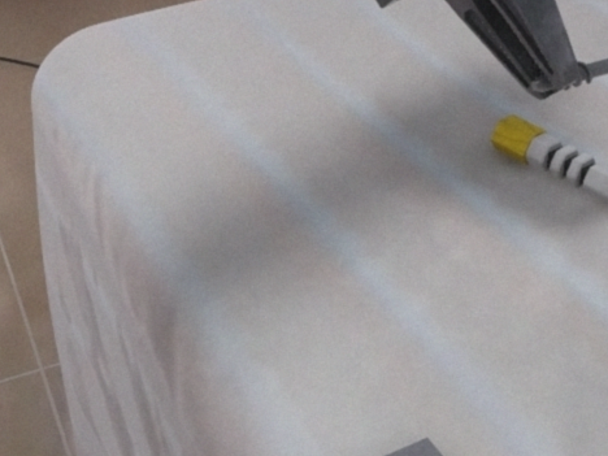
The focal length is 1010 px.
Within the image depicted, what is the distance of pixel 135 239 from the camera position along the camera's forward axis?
1.759ft

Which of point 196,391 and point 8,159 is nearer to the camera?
point 196,391

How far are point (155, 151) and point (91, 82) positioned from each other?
0.361ft

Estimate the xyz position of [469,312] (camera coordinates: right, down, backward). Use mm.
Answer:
(73, 37, -454)

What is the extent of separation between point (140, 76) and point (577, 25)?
0.31 meters

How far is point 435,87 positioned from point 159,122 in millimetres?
175

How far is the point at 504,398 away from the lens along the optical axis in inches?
16.16

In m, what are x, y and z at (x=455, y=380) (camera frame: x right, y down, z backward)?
(0.062, 0.062, -0.420)

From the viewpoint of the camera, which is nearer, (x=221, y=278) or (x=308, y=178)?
(x=221, y=278)

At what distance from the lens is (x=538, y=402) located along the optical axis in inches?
16.06

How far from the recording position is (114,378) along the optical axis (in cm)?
62.7

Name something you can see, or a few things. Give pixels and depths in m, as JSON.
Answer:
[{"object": "swing bolt", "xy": [604, 68], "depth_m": 0.463}]

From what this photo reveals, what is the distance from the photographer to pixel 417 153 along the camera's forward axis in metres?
0.57

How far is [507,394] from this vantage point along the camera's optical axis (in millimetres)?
412

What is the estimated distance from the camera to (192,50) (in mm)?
693

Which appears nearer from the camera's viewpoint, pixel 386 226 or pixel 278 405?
pixel 278 405

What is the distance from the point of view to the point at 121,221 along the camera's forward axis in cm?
55.3

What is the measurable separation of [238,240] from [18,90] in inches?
48.29
